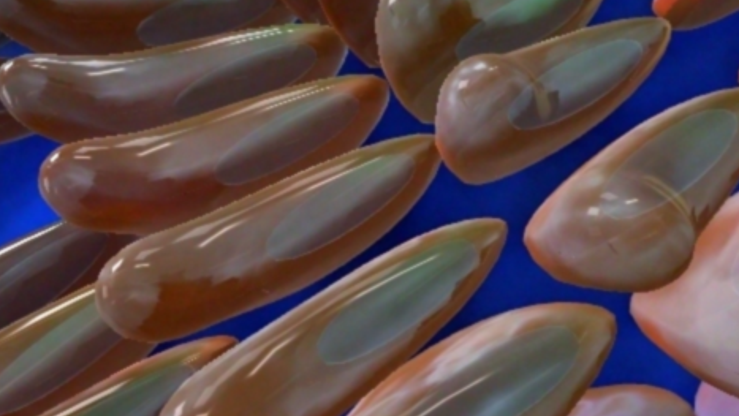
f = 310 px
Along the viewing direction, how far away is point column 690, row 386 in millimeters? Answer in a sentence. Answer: Point column 690, row 386 lies at roughly 86 millimeters from the camera.
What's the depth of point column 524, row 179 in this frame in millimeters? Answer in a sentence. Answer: From the look of it, point column 524, row 179 is 106 millimeters from the camera.
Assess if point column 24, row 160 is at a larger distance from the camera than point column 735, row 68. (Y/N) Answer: Y
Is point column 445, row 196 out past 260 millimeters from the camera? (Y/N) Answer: N
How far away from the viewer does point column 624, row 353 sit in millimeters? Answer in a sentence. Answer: The depth at point column 624, row 353 is 91 millimeters.
